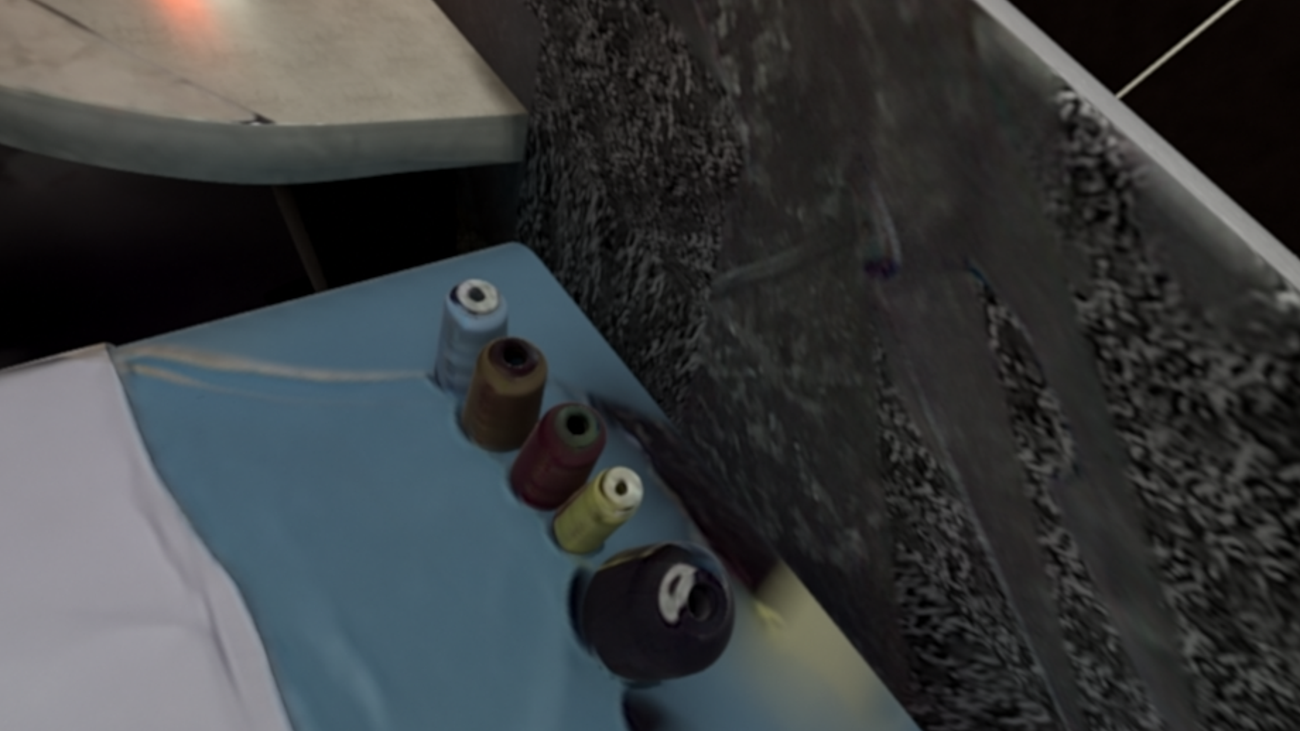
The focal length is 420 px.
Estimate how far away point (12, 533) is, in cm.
22.4
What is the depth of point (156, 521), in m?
0.25
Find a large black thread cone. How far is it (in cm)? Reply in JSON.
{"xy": [681, 588], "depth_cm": 24.7}
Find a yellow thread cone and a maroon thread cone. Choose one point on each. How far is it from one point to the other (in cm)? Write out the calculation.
Yellow thread cone: at (599, 522), depth: about 27.0 cm
Maroon thread cone: at (572, 429), depth: about 29.5 cm
Offset across the image: about 6.2 cm
Depth offset = 29.5 - 27.0 = 2.5 cm
Straight-line distance = sqrt(offset across the image^2 + depth offset^2) = sqrt(6.2^2 + 2.5^2) = 6.7 cm
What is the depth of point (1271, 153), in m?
0.26
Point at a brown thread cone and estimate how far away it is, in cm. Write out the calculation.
Position in the image: (513, 375)
Edges: (470, 385), (542, 404)
Apparent span = sqrt((542 - 470)^2 + (404 - 385)^2) = 74 px
Actual span: about 5.2 cm
Depth = focal length * actual span / apparent span = 420 * 5.2 / 74 = 29.5 cm
